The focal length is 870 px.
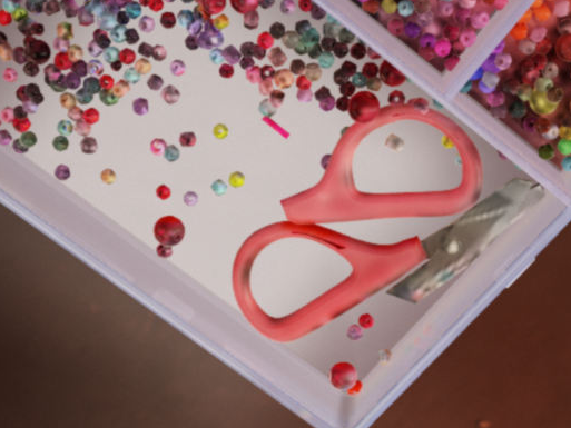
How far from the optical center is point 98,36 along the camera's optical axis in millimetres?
171

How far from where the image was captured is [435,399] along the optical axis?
7.57 inches

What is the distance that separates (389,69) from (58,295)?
0.090 meters

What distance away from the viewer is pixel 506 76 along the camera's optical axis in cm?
16.3

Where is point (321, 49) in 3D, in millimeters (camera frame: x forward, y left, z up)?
(167, -7, 31)

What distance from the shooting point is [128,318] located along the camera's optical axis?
7.73 inches

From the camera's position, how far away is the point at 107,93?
0.571 feet

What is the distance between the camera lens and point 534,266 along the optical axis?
0.585ft

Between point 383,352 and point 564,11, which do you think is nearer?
point 564,11

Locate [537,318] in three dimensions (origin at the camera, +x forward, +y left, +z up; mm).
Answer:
(182, -53, -22)

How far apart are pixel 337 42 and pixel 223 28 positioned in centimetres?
2.2

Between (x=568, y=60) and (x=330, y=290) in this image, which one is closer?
(x=568, y=60)

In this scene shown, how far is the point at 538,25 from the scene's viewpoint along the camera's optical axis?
0.159 metres

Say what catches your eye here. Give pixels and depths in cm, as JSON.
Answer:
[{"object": "small pink scissors", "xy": [360, 285], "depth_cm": 17.8}]

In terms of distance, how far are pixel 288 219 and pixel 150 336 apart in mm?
46

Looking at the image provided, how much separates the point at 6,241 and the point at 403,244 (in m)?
0.088

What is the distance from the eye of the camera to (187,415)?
0.203m
